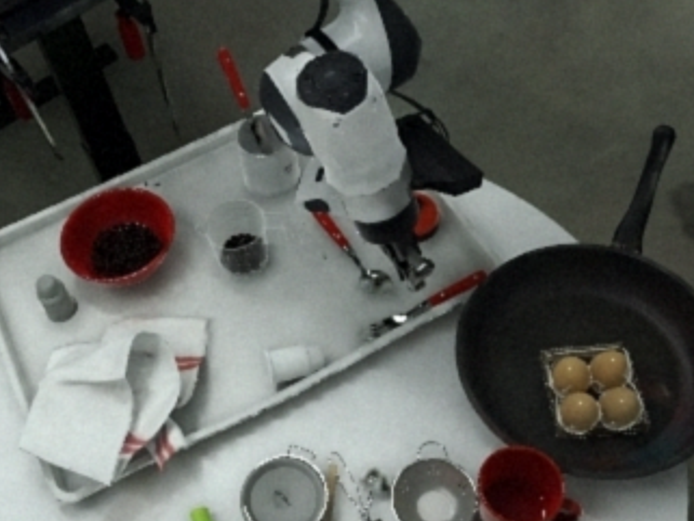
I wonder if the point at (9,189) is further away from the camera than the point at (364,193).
yes

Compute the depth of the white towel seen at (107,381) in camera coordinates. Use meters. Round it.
1.0

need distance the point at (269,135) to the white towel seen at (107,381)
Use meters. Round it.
0.4

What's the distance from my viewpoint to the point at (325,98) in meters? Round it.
0.8

